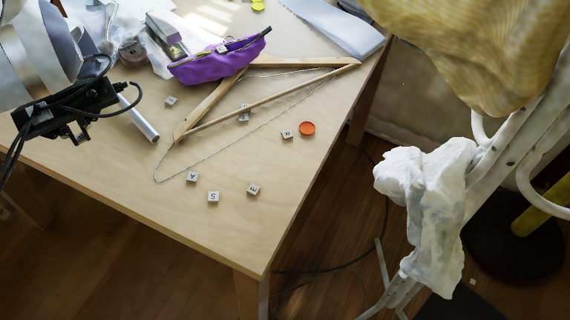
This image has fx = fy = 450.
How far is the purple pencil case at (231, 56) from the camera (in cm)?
93.3
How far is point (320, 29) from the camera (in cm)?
105.6
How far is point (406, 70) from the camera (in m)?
1.519
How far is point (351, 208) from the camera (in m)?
1.643
